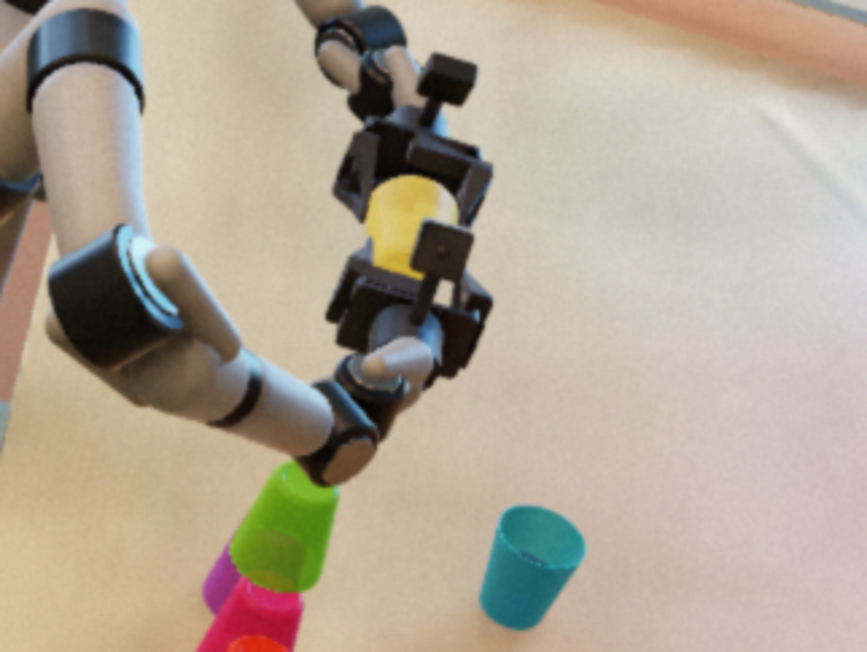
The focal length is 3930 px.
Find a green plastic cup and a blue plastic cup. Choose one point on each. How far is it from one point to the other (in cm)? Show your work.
Green plastic cup: at (289, 537), depth ≈ 308.7 cm
Blue plastic cup: at (534, 534), depth ≈ 331.2 cm
Gap across the image ≈ 21.3 cm
Depth gap = 331.2 - 308.7 = 22.5 cm
Straight-line distance = √(gap across the image² + depth gap²) = √(21.3² + 22.5²) = 31.0 cm
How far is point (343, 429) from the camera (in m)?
2.95
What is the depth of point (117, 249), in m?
2.74
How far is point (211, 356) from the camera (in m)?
2.79
